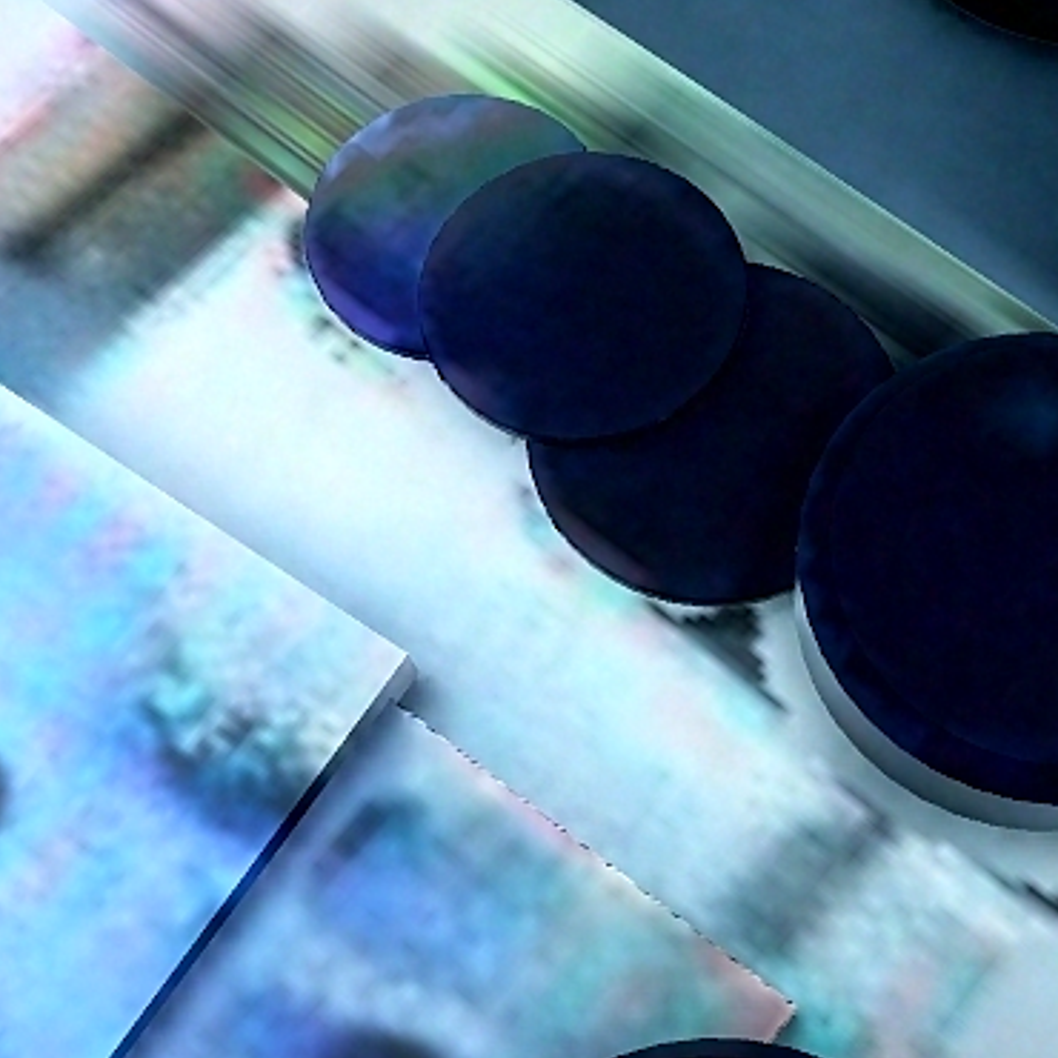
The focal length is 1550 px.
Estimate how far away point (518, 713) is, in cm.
19.0
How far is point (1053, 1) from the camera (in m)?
0.239
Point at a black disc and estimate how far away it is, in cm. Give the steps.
Pixel: (647, 293)
Edges: (417, 300), (748, 300)
Size in pixels = 748 - 417 = 331 px
Physical size: about 4.4 cm
Depth = focal length * physical size / size in pixels = 1550 * 4.4 / 331 = 20.6 cm
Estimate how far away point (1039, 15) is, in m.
0.243
